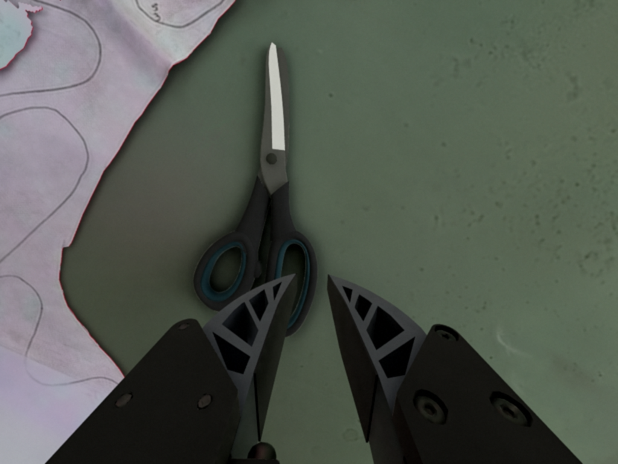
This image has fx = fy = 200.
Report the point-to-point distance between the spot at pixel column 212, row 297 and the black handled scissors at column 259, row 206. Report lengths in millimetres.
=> Approximately 78 millimeters.
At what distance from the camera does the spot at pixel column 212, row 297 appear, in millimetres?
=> That's 151 millimeters.
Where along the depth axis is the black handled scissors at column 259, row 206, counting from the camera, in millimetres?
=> Its depth is about 147 millimeters.
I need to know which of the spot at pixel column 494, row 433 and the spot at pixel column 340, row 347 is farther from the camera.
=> The spot at pixel column 340, row 347.
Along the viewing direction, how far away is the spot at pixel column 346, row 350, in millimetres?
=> 77 millimeters or so.
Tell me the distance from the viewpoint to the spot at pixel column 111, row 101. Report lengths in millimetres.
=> Estimated at 145 millimeters.
